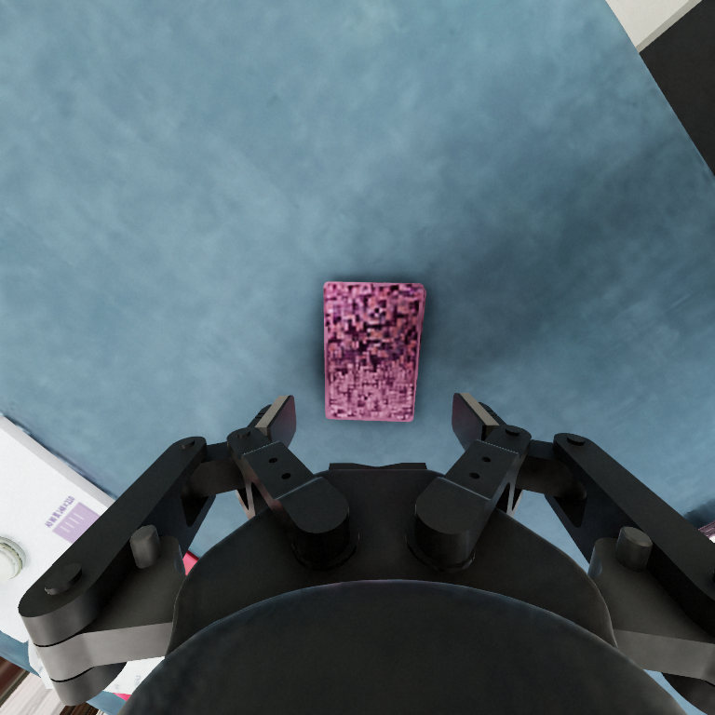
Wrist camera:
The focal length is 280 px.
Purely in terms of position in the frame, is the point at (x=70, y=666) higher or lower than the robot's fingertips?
lower
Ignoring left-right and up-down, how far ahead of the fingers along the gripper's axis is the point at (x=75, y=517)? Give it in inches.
1.3 in
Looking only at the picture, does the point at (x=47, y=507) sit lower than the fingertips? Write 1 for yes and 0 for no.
1
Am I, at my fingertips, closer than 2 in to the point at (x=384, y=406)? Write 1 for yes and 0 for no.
1
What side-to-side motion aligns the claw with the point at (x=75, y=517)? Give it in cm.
left: 24.0 cm
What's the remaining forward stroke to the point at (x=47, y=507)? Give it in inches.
1.3 in
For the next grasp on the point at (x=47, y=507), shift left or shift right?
left
